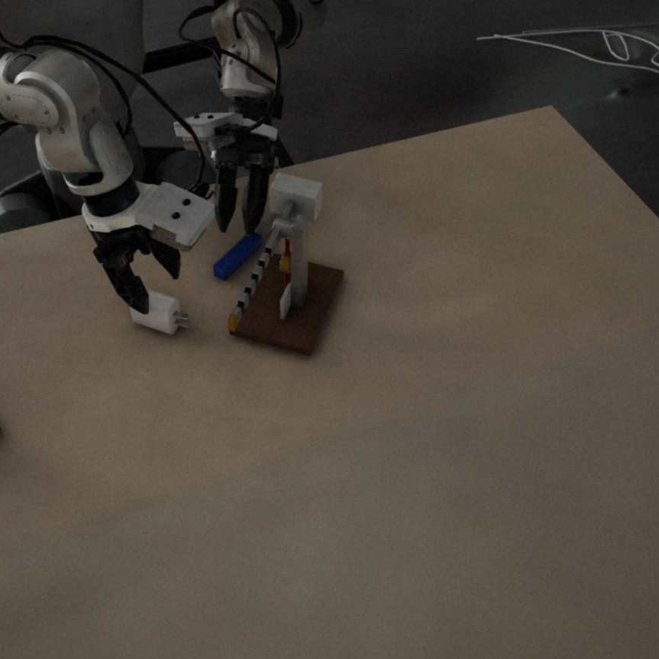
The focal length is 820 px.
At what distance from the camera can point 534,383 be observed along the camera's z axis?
85.0 cm

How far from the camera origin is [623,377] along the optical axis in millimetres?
860

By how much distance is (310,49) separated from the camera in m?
2.635

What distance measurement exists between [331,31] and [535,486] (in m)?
2.250

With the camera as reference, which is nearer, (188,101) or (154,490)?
(154,490)

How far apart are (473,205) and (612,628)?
529mm

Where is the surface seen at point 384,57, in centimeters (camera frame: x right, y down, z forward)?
(17.7, -86.8, 262.4)

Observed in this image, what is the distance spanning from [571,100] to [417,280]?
1.831 meters

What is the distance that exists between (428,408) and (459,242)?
0.805 ft

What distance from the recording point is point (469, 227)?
0.997 meters

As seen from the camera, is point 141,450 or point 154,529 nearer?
point 154,529

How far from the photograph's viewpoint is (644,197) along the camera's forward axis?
2.246 m

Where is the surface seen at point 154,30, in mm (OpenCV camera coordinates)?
(-562, -962, 2663)

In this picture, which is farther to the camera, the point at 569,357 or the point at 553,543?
the point at 569,357

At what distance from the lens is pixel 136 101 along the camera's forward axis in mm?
2418

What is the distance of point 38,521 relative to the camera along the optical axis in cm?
73.3

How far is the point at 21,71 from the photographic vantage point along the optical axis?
0.673 meters
